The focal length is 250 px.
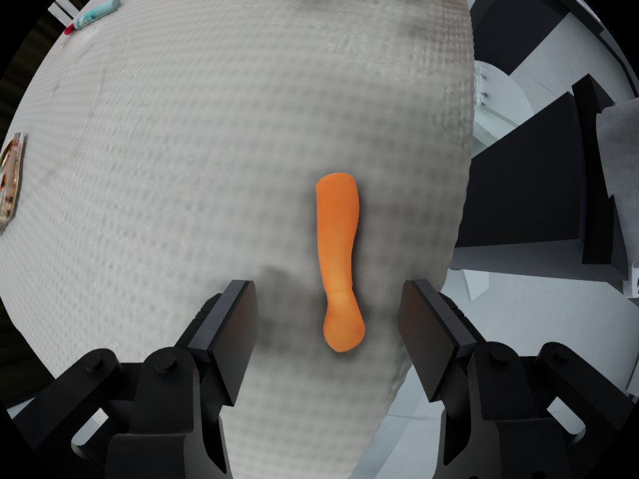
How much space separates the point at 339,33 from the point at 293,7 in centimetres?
4.6

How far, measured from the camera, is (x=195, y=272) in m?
0.105

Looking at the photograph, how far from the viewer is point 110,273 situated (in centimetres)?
10.7

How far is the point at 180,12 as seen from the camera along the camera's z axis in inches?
4.68

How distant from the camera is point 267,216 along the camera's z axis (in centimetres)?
10.5

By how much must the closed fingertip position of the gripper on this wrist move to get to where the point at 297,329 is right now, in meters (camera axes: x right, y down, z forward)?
(-0.013, 0.015, 0.021)

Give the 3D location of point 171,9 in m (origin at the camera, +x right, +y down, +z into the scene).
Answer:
(-0.131, -0.204, 0.120)

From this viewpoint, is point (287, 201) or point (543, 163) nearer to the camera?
point (287, 201)

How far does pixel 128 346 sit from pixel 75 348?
0.242 feet

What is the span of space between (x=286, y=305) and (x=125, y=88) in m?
0.189

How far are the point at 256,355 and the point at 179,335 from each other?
1.66 inches

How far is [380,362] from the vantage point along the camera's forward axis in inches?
3.94

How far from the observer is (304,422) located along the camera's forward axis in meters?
0.099

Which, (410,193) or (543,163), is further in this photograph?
(543,163)

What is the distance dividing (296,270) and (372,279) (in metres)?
0.033

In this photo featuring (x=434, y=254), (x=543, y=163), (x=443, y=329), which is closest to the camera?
(x=443, y=329)

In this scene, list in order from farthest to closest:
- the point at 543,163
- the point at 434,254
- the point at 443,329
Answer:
the point at 543,163
the point at 434,254
the point at 443,329

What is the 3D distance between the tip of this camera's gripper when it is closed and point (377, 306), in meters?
0.031

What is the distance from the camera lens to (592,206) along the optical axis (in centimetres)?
9.5

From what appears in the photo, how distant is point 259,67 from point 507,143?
0.275 meters

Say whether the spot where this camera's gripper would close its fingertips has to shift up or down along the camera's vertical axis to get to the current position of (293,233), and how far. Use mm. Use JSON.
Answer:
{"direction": "up", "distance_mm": 26}

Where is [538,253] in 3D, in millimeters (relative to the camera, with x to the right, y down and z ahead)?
(208, 13, 169)

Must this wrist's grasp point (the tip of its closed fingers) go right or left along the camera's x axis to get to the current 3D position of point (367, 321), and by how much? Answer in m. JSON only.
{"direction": "right", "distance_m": 0.017}

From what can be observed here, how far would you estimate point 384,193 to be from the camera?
10.4cm

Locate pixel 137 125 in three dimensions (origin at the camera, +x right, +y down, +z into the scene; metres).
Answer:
(-0.113, -0.071, 0.112)

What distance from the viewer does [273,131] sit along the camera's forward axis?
0.354ft

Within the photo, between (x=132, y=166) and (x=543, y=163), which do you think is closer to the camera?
(x=132, y=166)
